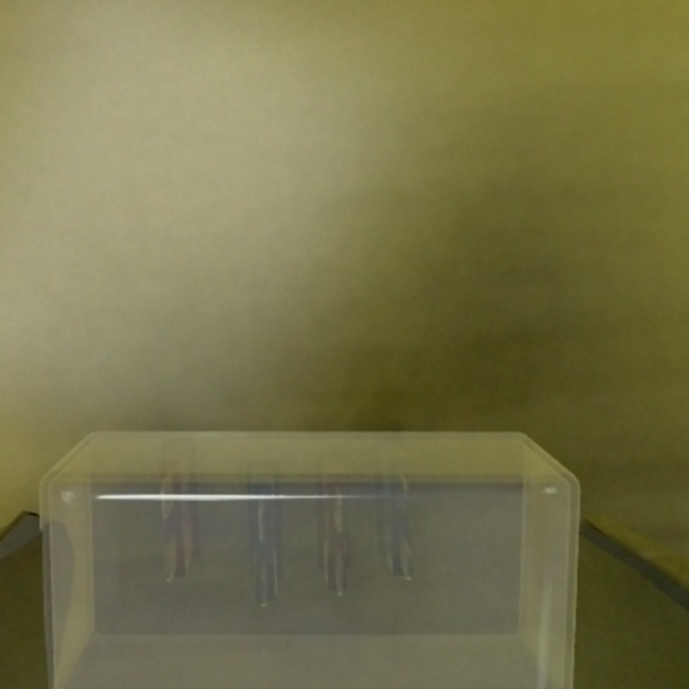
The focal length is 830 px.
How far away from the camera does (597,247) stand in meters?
0.135

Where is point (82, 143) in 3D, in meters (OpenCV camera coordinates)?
(-0.041, -0.031, 0.127)

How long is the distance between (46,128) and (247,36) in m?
0.034

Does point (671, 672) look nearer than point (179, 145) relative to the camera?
Yes

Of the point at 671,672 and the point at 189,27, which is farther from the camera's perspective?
the point at 189,27

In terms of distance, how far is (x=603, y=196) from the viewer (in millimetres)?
134

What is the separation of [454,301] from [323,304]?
0.021 metres

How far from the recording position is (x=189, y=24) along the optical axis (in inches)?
4.98

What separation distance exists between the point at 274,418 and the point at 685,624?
0.238 feet

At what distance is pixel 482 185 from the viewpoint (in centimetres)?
13.2

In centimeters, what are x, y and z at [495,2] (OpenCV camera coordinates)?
(2.3, -5.3, 12.9)

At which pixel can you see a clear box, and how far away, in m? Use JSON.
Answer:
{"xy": [477, 523], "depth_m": 0.099}

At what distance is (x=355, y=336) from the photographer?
13.3 cm

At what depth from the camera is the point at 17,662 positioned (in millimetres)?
91

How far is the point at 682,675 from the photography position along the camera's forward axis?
77mm

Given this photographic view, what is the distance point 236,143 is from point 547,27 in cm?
5.1

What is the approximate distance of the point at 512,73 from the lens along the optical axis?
0.131m
